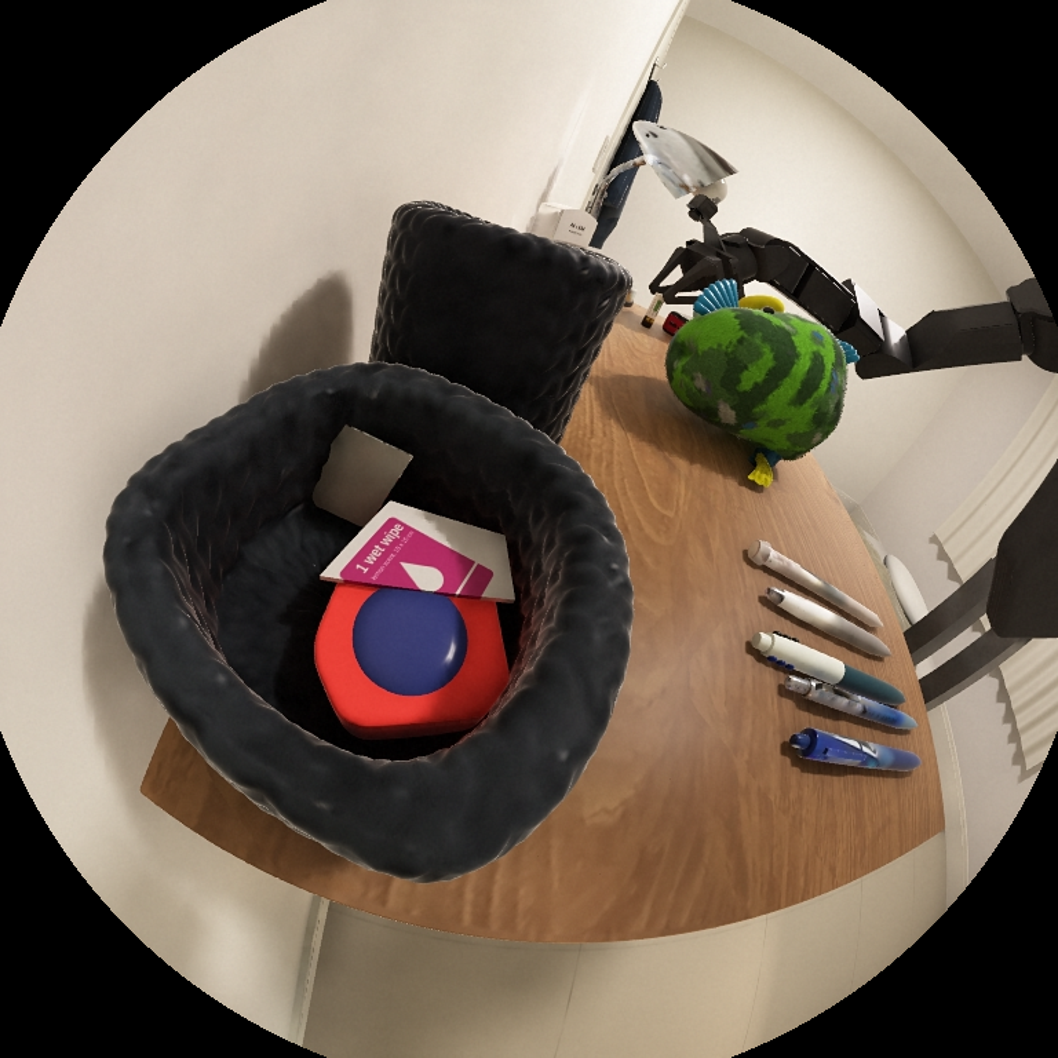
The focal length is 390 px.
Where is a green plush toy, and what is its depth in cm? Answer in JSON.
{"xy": [745, 393], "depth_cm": 20.3}
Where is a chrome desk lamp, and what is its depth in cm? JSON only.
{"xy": [692, 164], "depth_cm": 31.5}
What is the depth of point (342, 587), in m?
0.074
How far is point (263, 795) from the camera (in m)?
0.032
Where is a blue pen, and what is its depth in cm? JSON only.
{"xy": [825, 745], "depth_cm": 10.1}
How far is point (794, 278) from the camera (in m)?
0.378
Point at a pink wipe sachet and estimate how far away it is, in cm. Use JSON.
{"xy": [460, 566], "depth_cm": 8.5}
